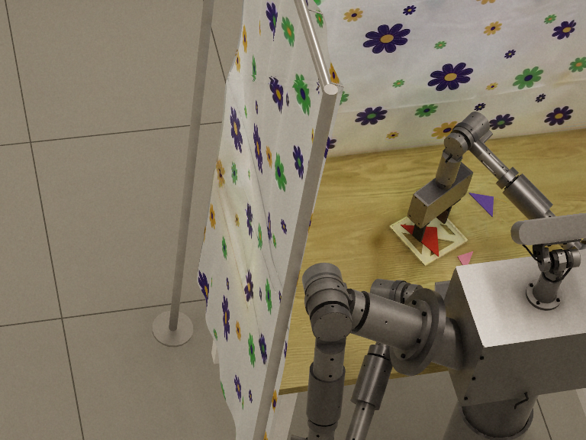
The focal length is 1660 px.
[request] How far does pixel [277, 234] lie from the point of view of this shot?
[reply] about 3.2 meters
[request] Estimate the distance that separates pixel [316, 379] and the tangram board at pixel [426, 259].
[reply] about 0.8 meters
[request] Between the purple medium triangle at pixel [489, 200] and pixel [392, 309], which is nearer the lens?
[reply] pixel [392, 309]
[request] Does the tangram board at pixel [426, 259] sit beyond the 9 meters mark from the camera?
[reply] no
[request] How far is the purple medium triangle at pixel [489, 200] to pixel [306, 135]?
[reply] about 1.0 meters
